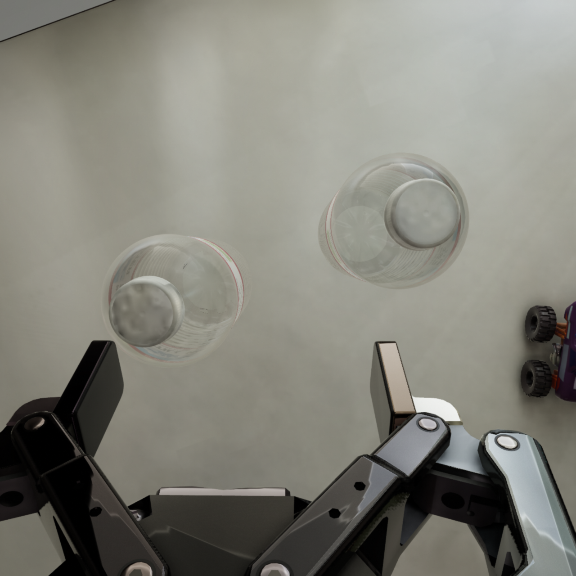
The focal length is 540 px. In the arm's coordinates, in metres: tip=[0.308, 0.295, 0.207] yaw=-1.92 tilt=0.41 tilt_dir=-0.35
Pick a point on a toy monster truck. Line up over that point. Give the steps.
Toy monster truck: pixel (542, 378)
Going straight down, the gripper lands at: (269, 293)
Gap right in the picture: about 0.194 m
Gap up in the picture: about -0.057 m
Picture right, in the arm's axes = (cos(yaw), sin(yaw)) = (cos(-1.92), sin(-1.92)) = (-0.342, -0.940)
Picture up, in the arm's axes = (-sin(yaw), cos(yaw)) = (0.940, -0.342)
Move = gap right * picture right + gap up * picture up = 0.194 * (-0.342, -0.940) + (-0.057) * (0.940, -0.342) = (-0.120, -0.163) m
Target = tip + move = (0.308, 0.295) + (-0.120, -0.163) = (0.188, 0.132) m
Distance to move = sqrt((-0.120)^2 + (-0.163)^2) = 0.202 m
Lined up before moving (within 0.02 m)? 0.202 >= 0.02, so no
